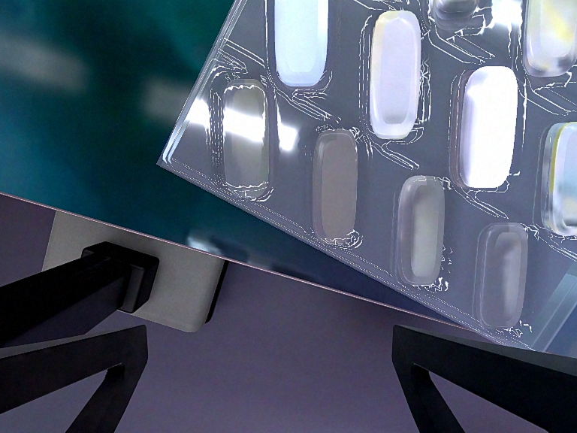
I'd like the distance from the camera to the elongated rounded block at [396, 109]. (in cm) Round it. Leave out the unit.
16
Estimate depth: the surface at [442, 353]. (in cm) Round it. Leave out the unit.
7
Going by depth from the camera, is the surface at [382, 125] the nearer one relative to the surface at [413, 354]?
no
